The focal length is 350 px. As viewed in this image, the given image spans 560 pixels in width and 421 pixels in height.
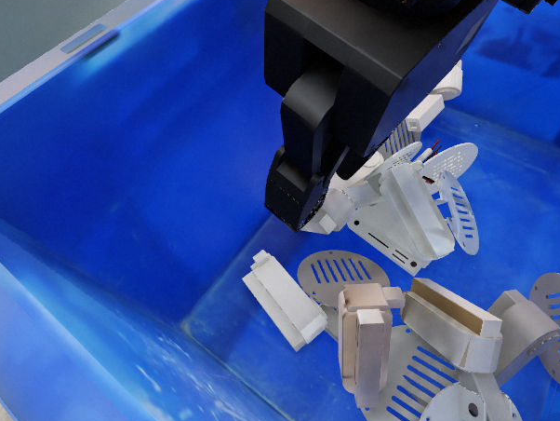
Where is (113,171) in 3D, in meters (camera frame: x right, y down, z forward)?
(-0.080, -0.019, 0.167)

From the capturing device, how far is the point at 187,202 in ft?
0.737

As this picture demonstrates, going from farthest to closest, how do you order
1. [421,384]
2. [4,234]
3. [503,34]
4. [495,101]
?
1. [495,101]
2. [503,34]
3. [421,384]
4. [4,234]

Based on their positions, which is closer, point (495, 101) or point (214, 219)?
point (214, 219)

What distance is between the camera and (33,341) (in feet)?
0.258

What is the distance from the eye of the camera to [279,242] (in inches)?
12.62

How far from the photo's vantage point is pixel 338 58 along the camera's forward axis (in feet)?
0.359

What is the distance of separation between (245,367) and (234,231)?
10.6cm

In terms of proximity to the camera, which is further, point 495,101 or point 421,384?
point 495,101

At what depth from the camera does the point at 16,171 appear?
13.1 cm

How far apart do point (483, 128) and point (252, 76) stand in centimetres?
27.9

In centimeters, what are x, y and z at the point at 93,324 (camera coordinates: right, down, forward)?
(-5.1, 3.1, 9.7)

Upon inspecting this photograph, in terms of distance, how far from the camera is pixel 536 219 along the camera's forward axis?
0.314 meters

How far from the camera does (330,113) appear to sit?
129mm

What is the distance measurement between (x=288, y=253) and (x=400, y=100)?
0.213 metres

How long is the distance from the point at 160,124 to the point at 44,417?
137mm

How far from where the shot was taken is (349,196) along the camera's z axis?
272 mm
